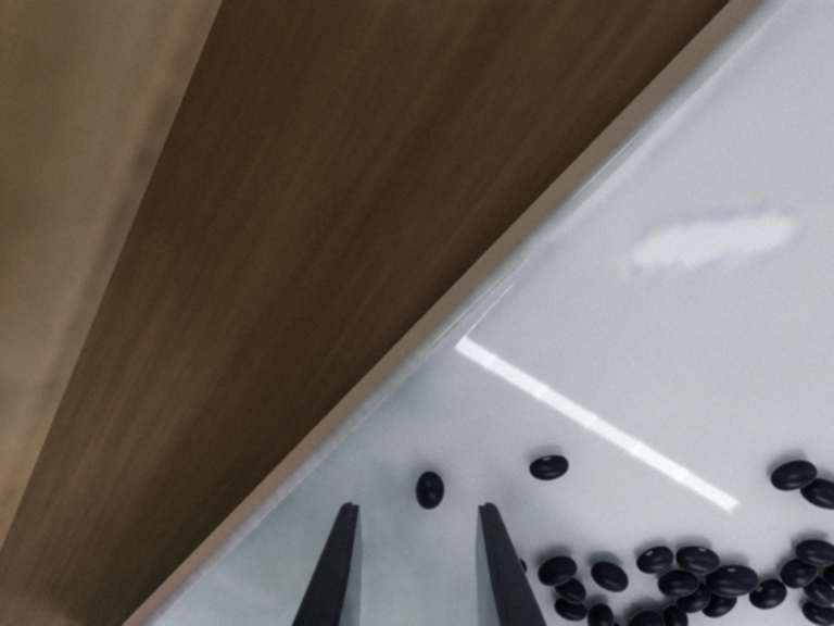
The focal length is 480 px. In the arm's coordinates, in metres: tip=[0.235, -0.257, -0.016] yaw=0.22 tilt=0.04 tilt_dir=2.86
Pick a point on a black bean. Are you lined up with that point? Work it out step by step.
Black bean: at (767, 595)
Going straight down, the gripper lands at: (421, 452)
Error right in the image ≈ 0.078 m
Error up in the image ≈ -0.035 m
Image right, in the arm's axes = (cos(yaw), sin(yaw)) = (cos(0.22), sin(0.22)) = (0.976, 0.218)
Image up, in the arm's axes = (-sin(yaw), cos(yaw)) = (-0.218, 0.976)
Move = error right * image right + error up * image up = 0.078 * (0.976, 0.218) + (-0.035) * (-0.218, 0.976) = (0.084, -0.017) m
Target = tip + move = (0.235, -0.257) + (0.084, -0.017) = (0.319, -0.274) m
Distance to move = sqrt(0.084^2 + (-0.017)^2) = 0.086 m
Lined up (within 0.02 m)? 0.086 >= 0.02, so no
